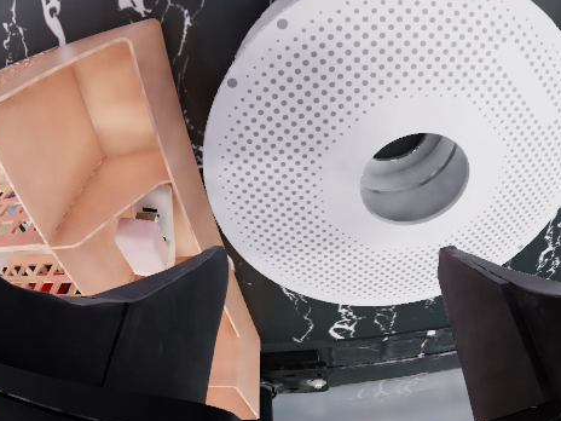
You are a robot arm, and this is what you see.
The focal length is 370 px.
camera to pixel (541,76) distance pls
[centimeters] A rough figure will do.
13 cm from the camera.
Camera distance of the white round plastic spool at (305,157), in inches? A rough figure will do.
Its depth is about 6 in.
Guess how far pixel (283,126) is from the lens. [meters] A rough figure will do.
Maybe 0.15 m.
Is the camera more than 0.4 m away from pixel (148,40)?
no
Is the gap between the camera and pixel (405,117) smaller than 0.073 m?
no
